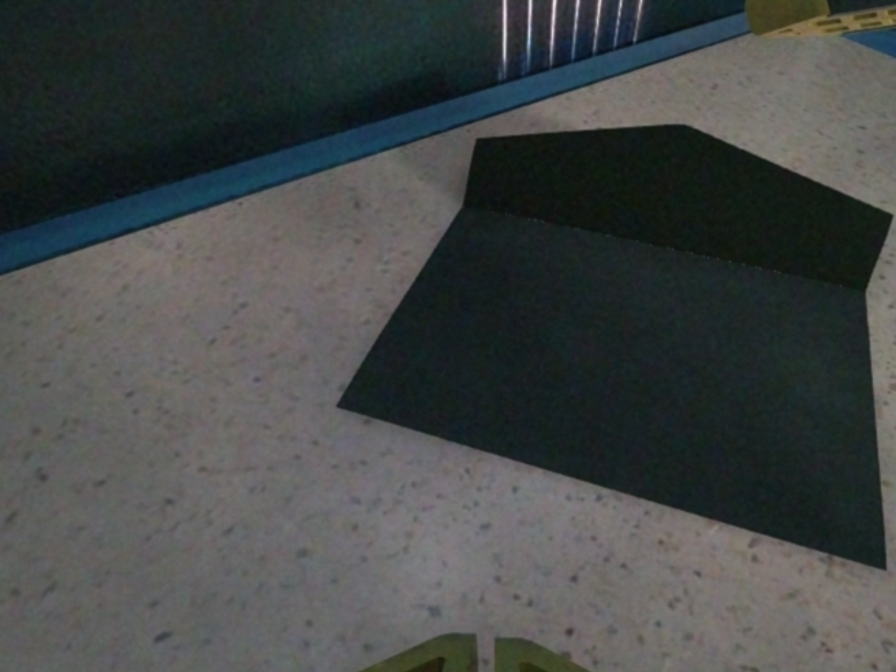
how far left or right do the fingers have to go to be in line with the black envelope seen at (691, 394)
Best guess: 6.7 cm right.
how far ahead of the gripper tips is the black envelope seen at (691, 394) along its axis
That'd be 12.5 cm.
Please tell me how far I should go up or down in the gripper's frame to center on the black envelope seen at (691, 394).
Move the gripper 1.2 cm down.
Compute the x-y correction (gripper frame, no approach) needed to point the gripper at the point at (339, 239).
The gripper should go 7.3 cm left and 2.7 cm up.
